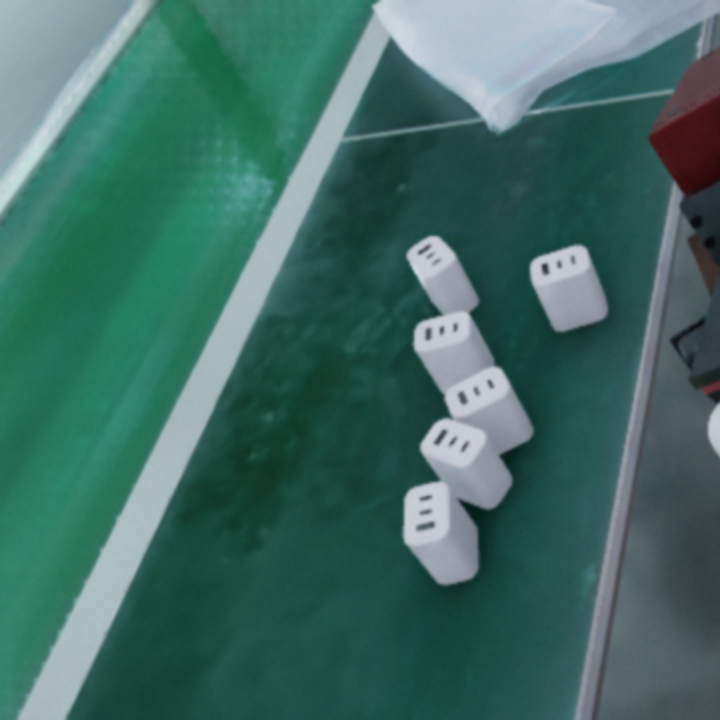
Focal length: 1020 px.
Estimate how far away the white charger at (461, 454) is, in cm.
66.7
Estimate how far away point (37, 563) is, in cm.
78.1
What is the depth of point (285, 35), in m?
1.21
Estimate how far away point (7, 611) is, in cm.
75.9
